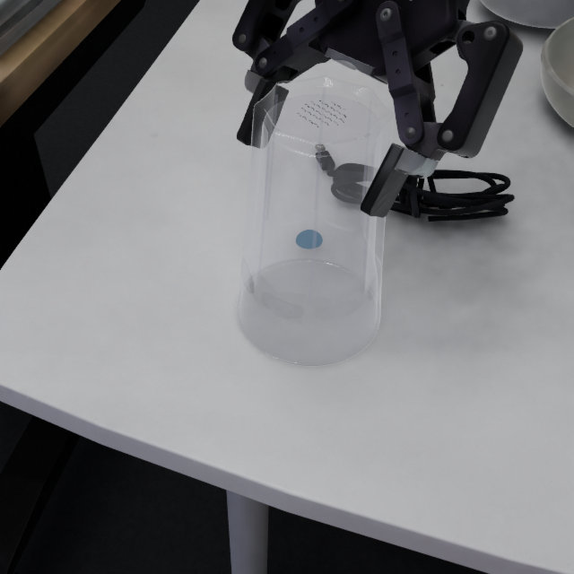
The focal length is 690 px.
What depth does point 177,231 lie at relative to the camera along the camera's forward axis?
498mm

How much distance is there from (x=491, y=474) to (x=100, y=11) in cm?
61.2

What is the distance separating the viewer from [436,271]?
477 millimetres

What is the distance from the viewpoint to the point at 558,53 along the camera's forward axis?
65.3 cm

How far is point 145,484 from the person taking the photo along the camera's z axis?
3.742ft

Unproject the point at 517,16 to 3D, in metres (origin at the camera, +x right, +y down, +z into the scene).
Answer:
(0.245, -0.288, 0.730)

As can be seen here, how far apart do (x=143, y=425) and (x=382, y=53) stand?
234mm

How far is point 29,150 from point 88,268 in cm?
40.5

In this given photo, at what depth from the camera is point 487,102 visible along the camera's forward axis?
314 millimetres

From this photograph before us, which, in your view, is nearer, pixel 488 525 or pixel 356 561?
pixel 488 525

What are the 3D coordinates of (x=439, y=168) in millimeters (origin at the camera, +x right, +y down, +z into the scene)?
(126, -98, 564)

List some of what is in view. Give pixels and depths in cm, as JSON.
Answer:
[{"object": "beige plate", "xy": [556, 92], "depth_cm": 58.7}, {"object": "black coiled cable", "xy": [407, 201], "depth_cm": 50.2}]

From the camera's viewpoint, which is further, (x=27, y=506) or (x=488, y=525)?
(x=27, y=506)

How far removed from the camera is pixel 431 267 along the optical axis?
1.572 ft

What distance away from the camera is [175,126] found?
59.6cm

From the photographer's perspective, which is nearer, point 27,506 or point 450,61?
point 450,61

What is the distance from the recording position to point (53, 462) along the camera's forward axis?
3.260ft

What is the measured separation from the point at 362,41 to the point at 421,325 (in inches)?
7.25
